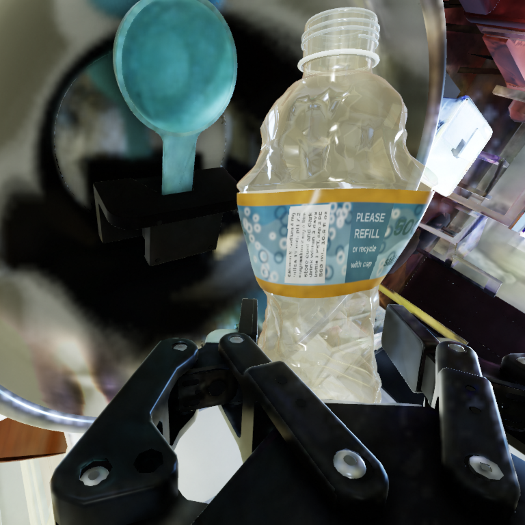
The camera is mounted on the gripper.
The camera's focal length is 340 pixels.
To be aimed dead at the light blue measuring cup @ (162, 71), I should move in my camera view up.
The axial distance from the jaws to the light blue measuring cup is 84 mm.
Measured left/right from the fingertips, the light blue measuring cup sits 89 mm to the left.
